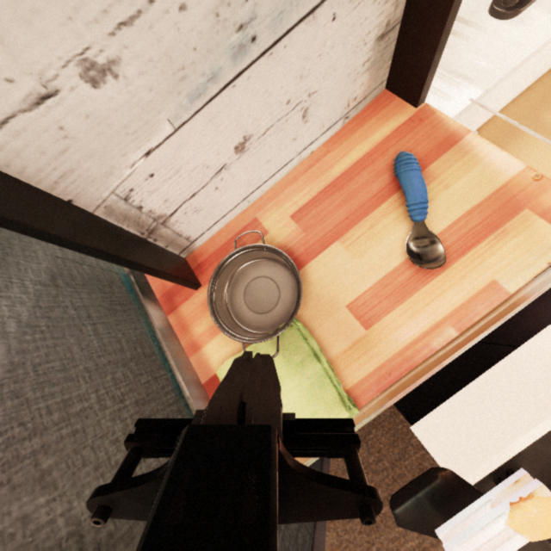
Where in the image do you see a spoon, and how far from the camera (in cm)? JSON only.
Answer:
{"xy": [422, 248], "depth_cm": 20.8}

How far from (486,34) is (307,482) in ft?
1.465

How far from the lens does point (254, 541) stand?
1.66 inches

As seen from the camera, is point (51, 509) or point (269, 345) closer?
point (51, 509)

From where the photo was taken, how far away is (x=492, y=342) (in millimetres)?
357

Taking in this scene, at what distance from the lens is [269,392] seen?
101 mm

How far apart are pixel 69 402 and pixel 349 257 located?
0.267 m

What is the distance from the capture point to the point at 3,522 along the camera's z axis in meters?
0.107

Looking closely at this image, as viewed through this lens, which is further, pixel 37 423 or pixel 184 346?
pixel 184 346

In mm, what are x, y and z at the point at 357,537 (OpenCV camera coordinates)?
(223, 713, 579)

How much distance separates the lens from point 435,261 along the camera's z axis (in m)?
0.200

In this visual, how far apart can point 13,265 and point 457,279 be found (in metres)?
0.411

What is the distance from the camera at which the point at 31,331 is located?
0.172 m

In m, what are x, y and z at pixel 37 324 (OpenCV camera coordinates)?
(-0.200, 0.041, 0.179)

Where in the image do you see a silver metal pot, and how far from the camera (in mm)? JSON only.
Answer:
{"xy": [267, 290], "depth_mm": 237}

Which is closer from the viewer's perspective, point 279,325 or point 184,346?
point 279,325

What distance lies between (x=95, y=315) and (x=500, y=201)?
42.2 cm

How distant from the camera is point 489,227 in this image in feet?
0.657

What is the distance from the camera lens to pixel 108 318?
0.777ft
